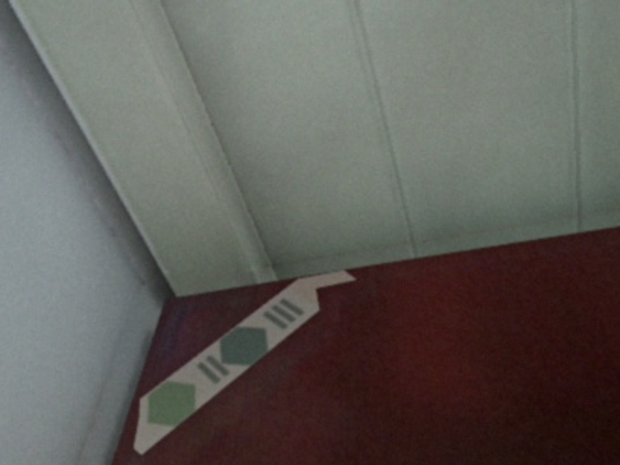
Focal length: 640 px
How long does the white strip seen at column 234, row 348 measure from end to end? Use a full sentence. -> Tip to tip, the white strip seen at column 234, row 348 measures about 0.151 m.
